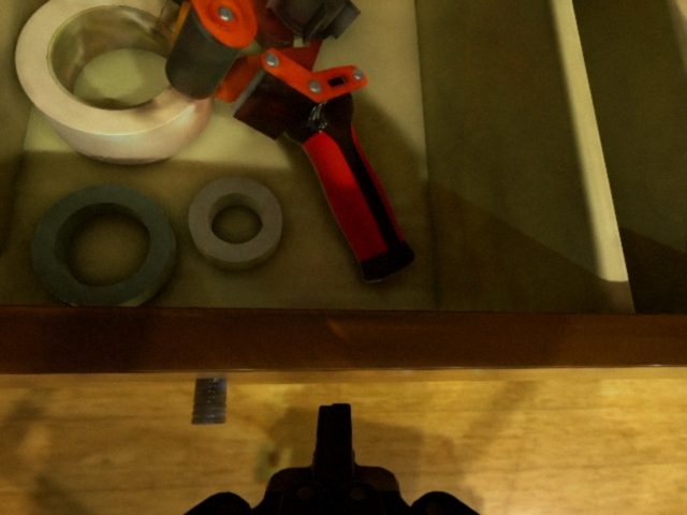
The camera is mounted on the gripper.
Of the spot at (644, 476) and the red packing tape gun located at (259, 84), the more remote from the camera is the spot at (644, 476).
In the real scene, the spot at (146, 62) and the red packing tape gun located at (259, 84) are separated by 12.2 centimetres, point to point.
Seen from the camera, the spot at (292, 29) lies at a depth of 33.5 centimetres.
The range from the camera to the spot at (349, 506) is 10.9 centimetres.
The spot at (559, 249) sits 18.8 centimetres from the camera.
The spot at (519, 230) is at a depth of 21.8 centimetres.
